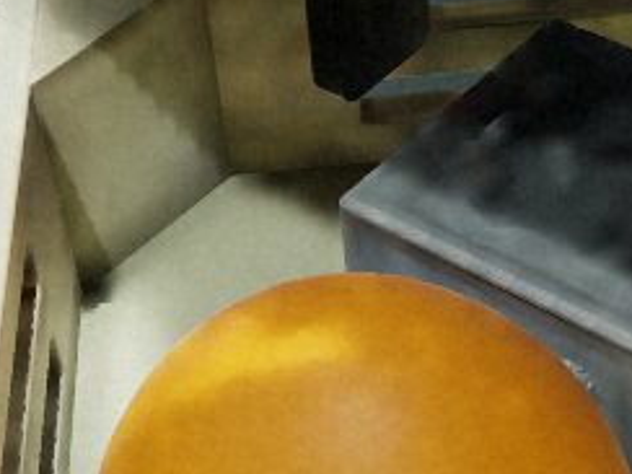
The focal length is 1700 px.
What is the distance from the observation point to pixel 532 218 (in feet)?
0.788

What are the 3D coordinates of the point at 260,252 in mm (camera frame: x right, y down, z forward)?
(-10, 3, 316)

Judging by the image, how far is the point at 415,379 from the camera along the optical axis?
0.198m

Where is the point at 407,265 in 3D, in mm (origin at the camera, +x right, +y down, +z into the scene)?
(13, 4, 245)

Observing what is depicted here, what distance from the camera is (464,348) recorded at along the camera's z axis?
0.203 metres

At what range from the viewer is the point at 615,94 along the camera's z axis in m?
0.261

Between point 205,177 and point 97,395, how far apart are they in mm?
53

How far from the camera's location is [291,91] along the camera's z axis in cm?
32.0

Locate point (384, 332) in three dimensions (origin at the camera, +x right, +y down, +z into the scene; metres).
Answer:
(0.008, 0.011, 0.203)

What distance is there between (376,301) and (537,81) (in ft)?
0.223

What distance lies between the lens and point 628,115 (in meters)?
0.255

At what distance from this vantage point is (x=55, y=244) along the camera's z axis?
289mm

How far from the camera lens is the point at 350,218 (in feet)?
0.802

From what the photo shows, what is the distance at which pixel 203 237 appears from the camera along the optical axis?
0.321m
